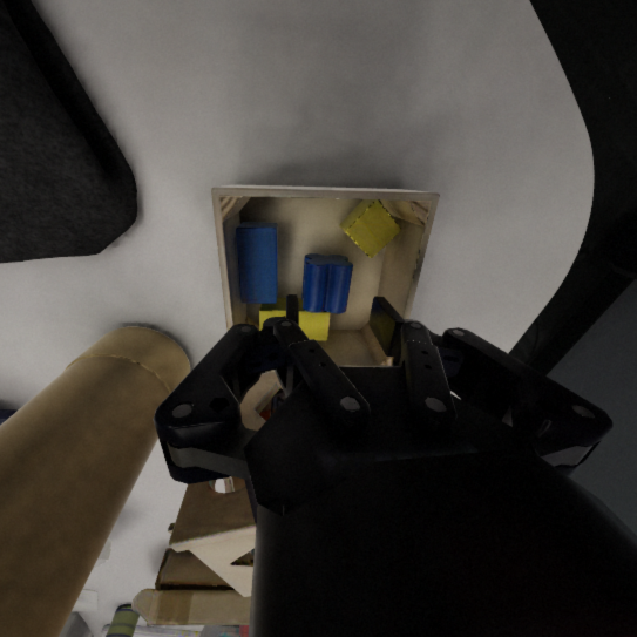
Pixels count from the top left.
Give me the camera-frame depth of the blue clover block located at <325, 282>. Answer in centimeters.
roughly 19.9 cm
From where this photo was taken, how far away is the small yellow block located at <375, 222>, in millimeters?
roughly 186 mm
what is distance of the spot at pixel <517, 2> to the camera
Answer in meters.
roughly 0.165 m
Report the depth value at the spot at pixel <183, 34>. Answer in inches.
roughly 5.8 in
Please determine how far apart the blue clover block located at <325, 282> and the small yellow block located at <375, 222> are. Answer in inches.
roughly 2.2 in
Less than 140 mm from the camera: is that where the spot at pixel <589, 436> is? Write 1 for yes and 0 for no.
1
